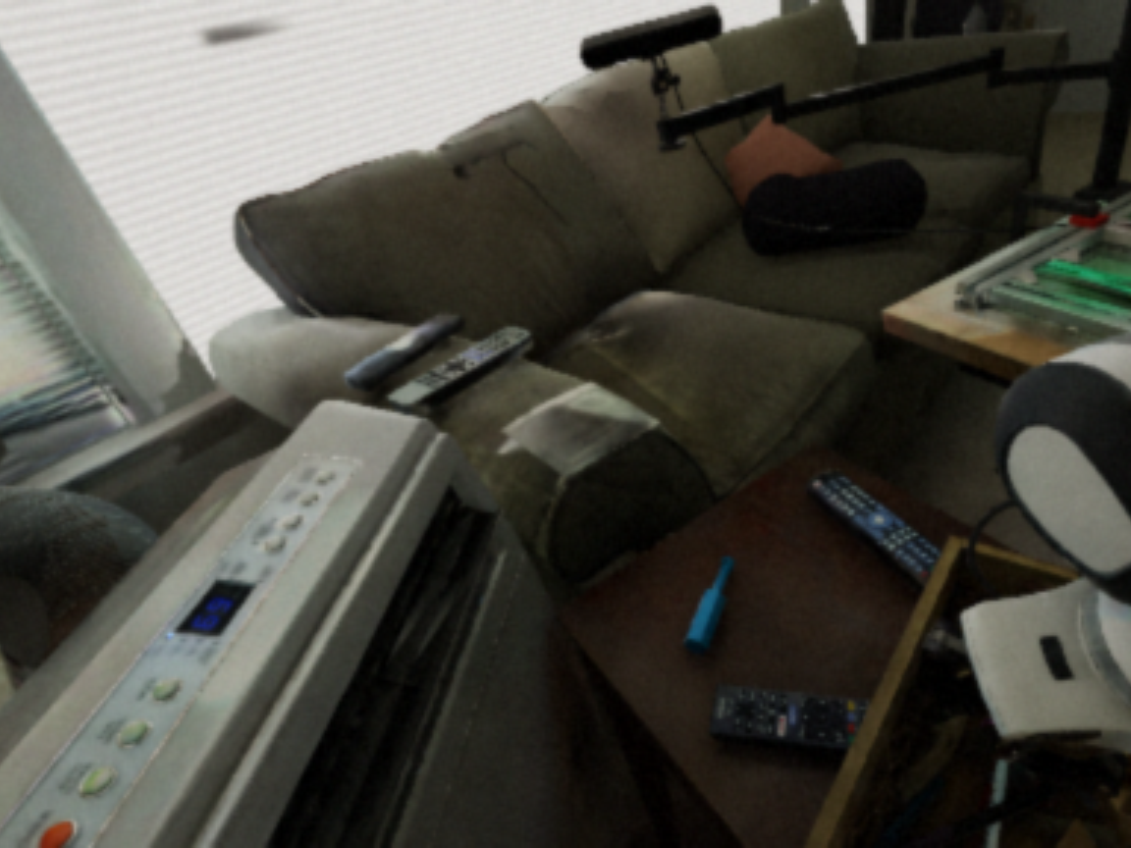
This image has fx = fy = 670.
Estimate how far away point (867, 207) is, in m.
1.55
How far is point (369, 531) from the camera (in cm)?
50.3
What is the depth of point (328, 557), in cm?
46.4
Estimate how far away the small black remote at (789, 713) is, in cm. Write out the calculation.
Real span: about 4.5 cm
Edge pixels: (786, 750), (792, 692)
Apparent span = sqrt((792 - 786)^2 + (750 - 692)^2) = 58 px
Distance from the camera = focal length * real span / apparent span = 670 * 4.5 / 58 = 52.0 cm
